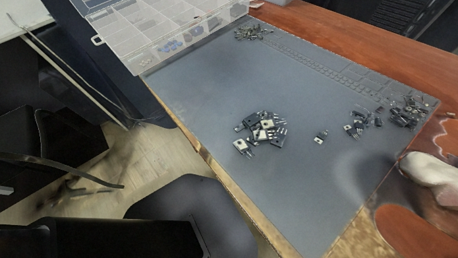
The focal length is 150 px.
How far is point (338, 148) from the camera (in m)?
0.201
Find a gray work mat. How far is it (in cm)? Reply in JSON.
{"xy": [330, 198], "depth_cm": 17.5}
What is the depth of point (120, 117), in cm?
111.0
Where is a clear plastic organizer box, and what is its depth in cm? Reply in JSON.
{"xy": [161, 29], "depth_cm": 32.0}
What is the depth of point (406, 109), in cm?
21.6
